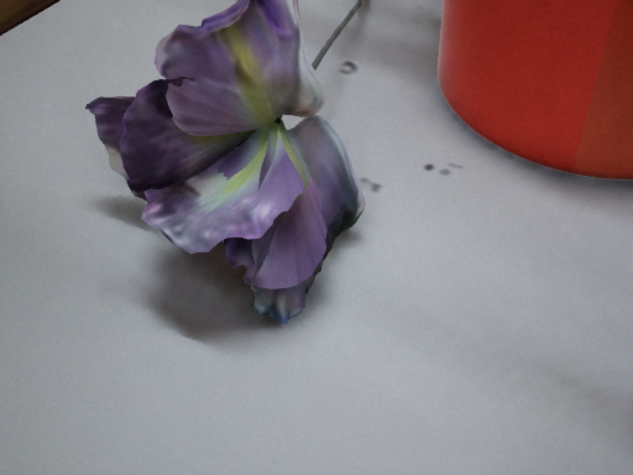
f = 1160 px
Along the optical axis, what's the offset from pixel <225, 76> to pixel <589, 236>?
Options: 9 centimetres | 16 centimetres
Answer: 9 centimetres
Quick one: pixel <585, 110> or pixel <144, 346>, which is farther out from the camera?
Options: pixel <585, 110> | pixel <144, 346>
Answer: pixel <585, 110>
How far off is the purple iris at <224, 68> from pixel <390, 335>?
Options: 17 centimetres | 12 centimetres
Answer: 12 centimetres
